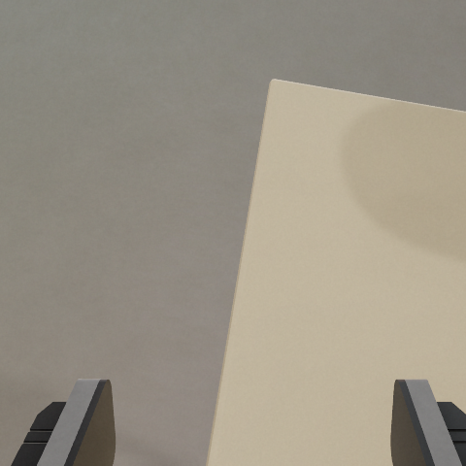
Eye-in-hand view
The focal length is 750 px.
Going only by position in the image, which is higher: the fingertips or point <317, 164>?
Point <317, 164>.
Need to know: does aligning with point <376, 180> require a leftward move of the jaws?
No.
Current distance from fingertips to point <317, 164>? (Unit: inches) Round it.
About 10 inches.
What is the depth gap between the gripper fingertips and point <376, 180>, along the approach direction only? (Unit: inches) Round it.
About 10 inches.
